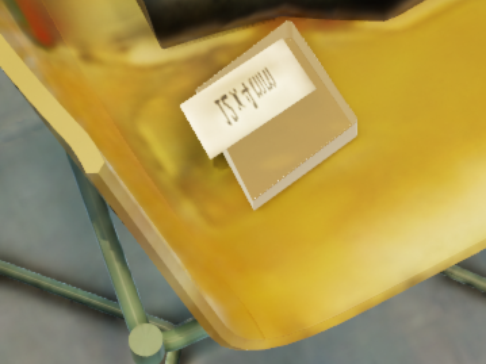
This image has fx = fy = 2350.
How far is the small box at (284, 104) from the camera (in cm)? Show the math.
Actual span ≈ 8.0 cm
Endpoints: (210, 159), (327, 74)
Span in the image = √((327 − 210)² + (159 − 74)²) = 145 px
Depth = focal length × actual span / span in the image = 2350 × 8.0 / 145 = 129.7 cm
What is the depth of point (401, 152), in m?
1.25
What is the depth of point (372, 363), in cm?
197.0
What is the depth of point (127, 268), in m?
1.27
